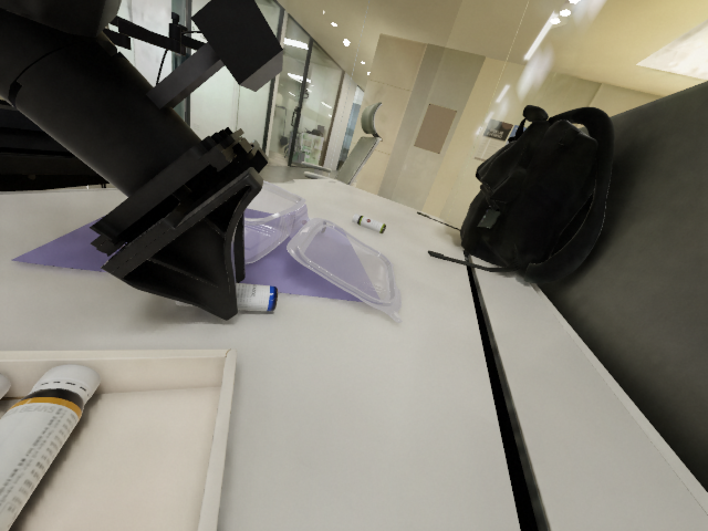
How much distance separates the camera from the spot at (92, 422)?
about 4.9 in

Compare the clear plastic container at (335, 243) with the black backpack at (518, 227): which one is closer to the camera?
the clear plastic container

Range to the chair at (361, 147)?
about 71.0 in

How much distance separates the camera from the white bottle at (256, 297)?
about 8.7 in

Tell me: the spot at (454, 441) or the spot at (4, 242), which is nearer the camera?
the spot at (454, 441)

